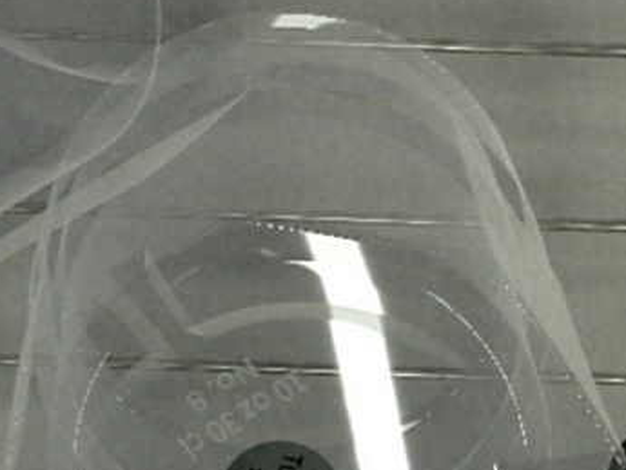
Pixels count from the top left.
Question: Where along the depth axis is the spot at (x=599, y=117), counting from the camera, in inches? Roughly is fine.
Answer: About 9 inches.

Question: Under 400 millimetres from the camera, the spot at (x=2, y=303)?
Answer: Yes.

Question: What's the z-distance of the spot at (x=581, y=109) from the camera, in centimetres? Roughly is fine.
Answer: That's 23 centimetres.

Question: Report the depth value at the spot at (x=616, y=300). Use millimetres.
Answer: Close to 239 millimetres.

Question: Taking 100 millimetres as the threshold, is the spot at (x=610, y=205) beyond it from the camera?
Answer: Yes.

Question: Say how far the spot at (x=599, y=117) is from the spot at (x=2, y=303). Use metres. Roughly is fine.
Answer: Approximately 0.12 metres.

